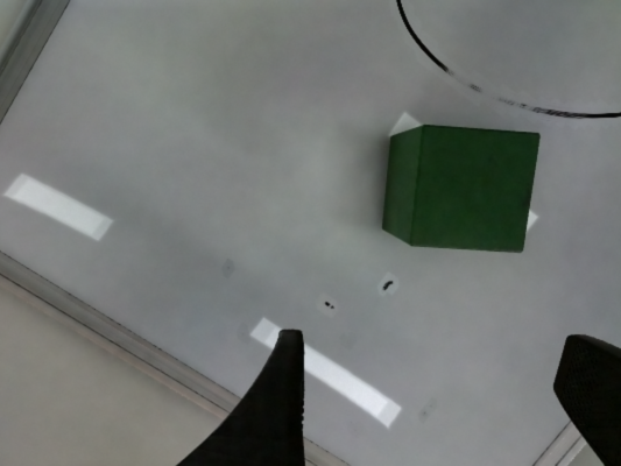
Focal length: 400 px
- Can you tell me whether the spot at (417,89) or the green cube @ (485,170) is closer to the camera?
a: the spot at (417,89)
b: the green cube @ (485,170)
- b
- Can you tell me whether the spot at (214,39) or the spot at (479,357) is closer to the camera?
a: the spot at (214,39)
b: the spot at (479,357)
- a
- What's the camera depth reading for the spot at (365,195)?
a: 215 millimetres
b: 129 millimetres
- a
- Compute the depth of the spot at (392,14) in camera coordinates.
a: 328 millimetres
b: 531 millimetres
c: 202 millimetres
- c
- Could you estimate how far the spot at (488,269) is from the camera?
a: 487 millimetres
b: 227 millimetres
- b
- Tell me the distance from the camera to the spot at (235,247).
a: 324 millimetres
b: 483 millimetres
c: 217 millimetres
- c
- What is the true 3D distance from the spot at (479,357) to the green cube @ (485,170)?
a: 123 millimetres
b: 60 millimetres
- a
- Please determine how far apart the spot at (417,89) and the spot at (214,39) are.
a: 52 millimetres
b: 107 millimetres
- b
